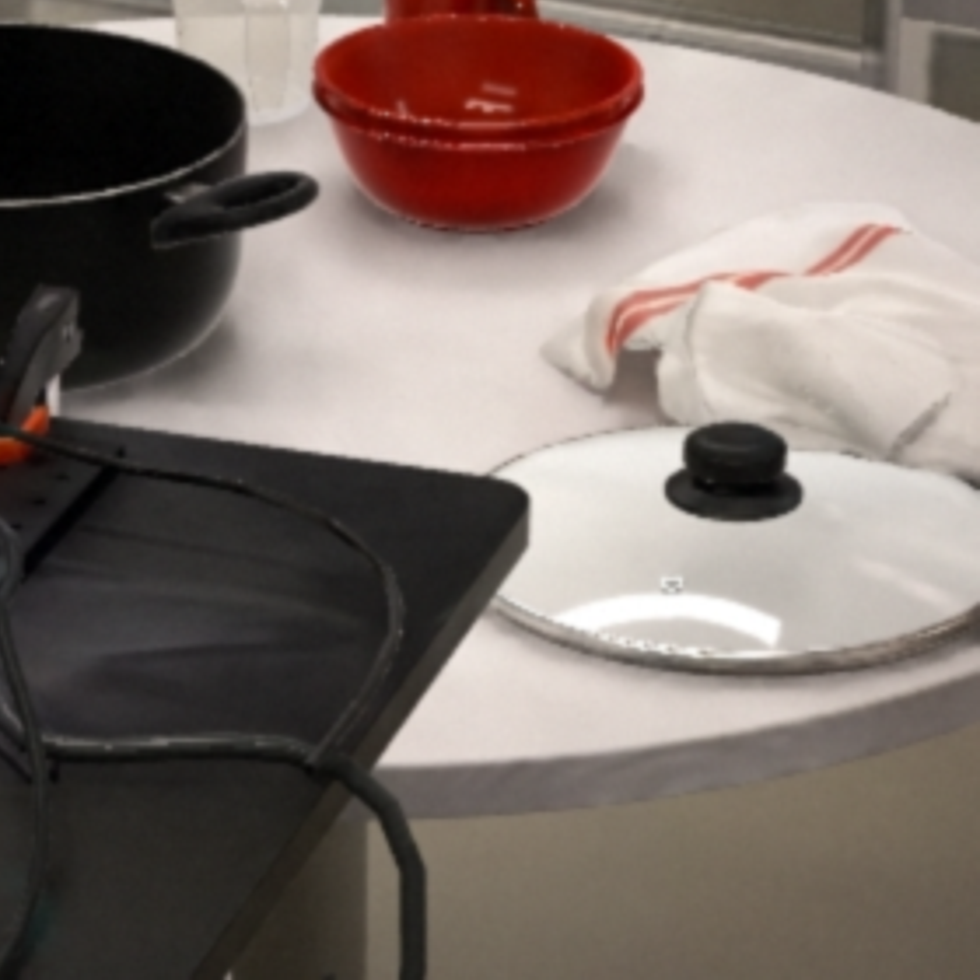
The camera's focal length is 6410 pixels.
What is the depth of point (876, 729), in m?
2.659
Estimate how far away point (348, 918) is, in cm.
311.6
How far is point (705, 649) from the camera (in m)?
2.671
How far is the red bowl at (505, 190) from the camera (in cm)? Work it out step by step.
Physical size ≈ 13.3 cm
Edges: (340, 157), (612, 157)
Apparent size = 612 - 340 = 272 px
Distance from the camera = focal length · physical size / apparent size = 6410 · 13.3 / 272 = 313.4 cm
